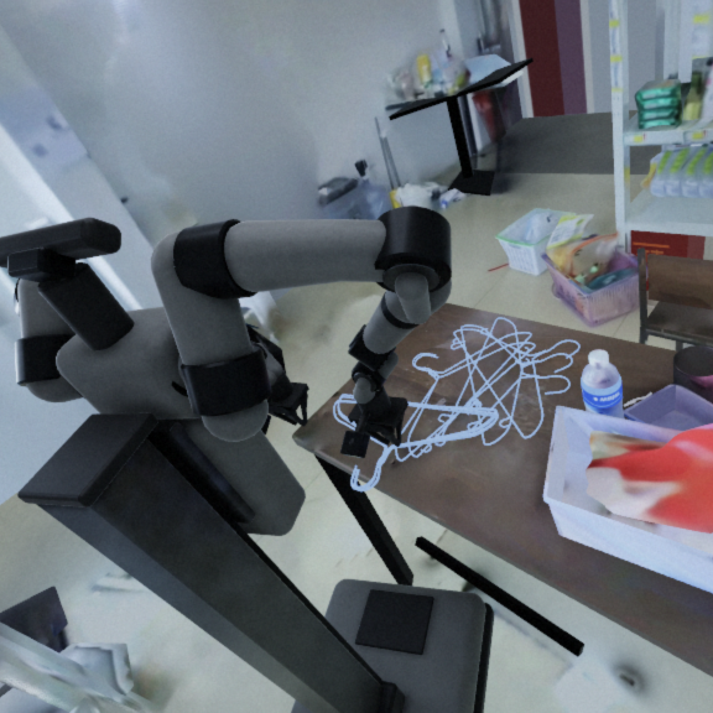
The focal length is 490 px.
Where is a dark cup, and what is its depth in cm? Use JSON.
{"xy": [706, 379], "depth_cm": 88.7}
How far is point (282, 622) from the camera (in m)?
0.835
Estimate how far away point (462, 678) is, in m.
1.218
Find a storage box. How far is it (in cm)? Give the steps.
Location: (662, 488)
Edges: (637, 564), (688, 429)
Apparent size = sqrt((688 - 637)^2 + (564 - 429)^2) = 144 px
Real size ≈ 22.2 cm
Depth = focal length * real size / apparent size = 490 * 22.2 / 144 = 75.5 cm
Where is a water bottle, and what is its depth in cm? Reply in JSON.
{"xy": [605, 388], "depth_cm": 83.6}
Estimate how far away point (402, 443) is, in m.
1.064
